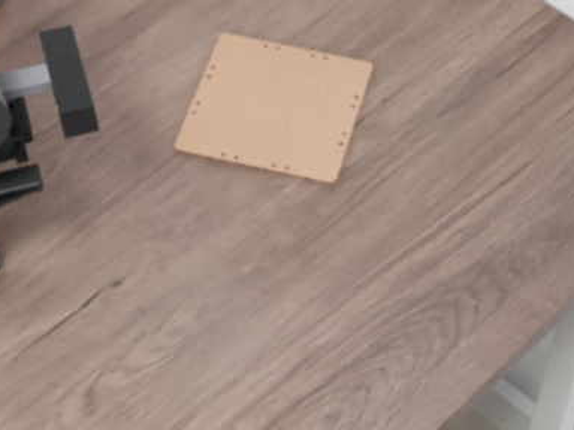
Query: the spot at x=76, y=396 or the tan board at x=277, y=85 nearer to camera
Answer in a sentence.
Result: The spot at x=76, y=396 sits closer.
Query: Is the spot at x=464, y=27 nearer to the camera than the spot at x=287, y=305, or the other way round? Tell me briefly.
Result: Going with the spot at x=287, y=305.
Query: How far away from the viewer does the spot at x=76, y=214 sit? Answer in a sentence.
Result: I'd estimate 4.2 ft.
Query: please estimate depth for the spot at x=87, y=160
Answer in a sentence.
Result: I'd say 4.3 ft.
